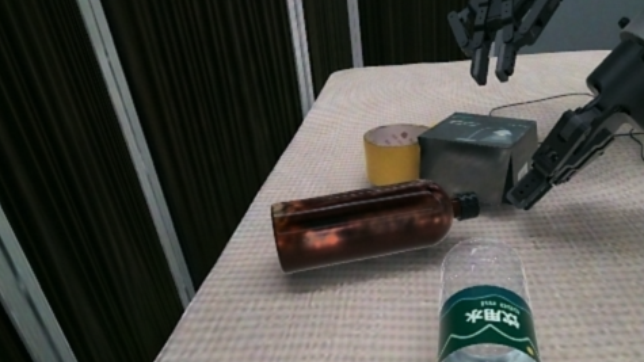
From where the picture was taken, the brown bottle at (308,244) is about 41.3 cm away.
Seen from the camera, the spot at pixel (359,19) lies at a depth of 185.0 cm.
In the real scene, the brown bottle at (308,244) and the spot at pixel (332,56) are separated by 130.2 cm, point to point.
By my estimate, the spot at pixel (510,15) is 52.8 cm from the camera.
Of the two, the spot at pixel (601,332) and the spot at pixel (11,187), the farther is the spot at pixel (11,187).
